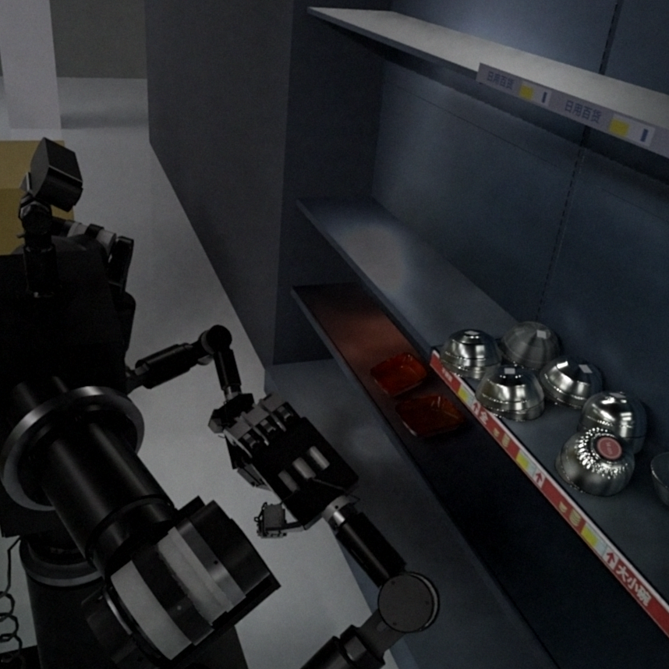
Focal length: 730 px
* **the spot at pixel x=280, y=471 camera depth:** 3.3 feet
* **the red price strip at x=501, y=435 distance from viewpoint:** 5.4 feet
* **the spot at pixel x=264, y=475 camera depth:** 3.3 feet
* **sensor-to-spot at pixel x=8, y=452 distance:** 2.5 feet
